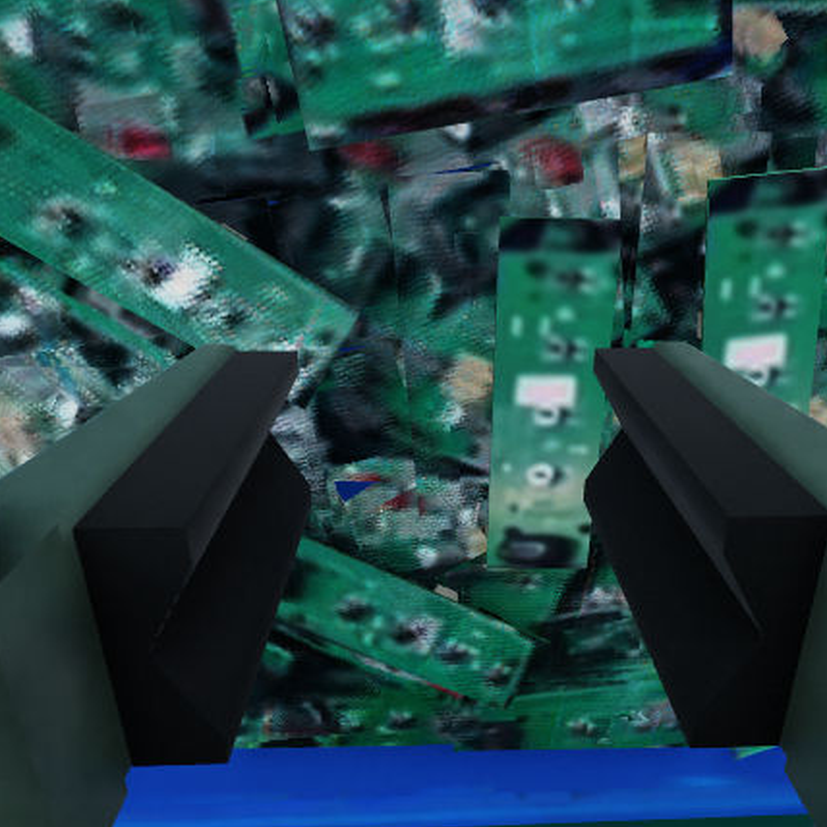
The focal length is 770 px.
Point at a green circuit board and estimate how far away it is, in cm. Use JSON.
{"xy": [557, 368], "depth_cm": 17.4}
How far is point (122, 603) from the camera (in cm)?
5.5
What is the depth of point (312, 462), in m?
0.195
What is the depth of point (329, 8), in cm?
14.2
